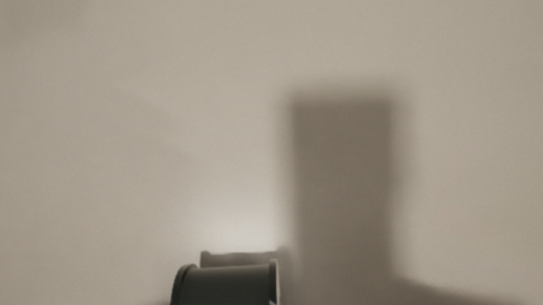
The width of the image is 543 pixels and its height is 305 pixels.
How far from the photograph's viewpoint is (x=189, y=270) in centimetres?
11.4

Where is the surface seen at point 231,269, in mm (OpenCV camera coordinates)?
(-8, 25, 112)

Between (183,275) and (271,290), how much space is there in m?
0.019

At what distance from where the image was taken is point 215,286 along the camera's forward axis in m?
0.105

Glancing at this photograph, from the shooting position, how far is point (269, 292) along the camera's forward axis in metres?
0.102

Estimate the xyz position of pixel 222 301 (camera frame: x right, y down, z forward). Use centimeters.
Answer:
(-0.9, 2.8, 10.2)

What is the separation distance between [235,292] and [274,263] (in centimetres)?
1.2

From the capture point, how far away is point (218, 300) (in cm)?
10.2

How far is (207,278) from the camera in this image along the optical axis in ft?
0.354

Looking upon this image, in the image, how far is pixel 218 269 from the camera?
11.3 centimetres

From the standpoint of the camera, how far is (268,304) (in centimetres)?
10.1

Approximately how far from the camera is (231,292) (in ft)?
0.338

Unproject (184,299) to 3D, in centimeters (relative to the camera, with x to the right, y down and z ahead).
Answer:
(-1.7, 2.8, 10.3)

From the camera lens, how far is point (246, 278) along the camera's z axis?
107 millimetres
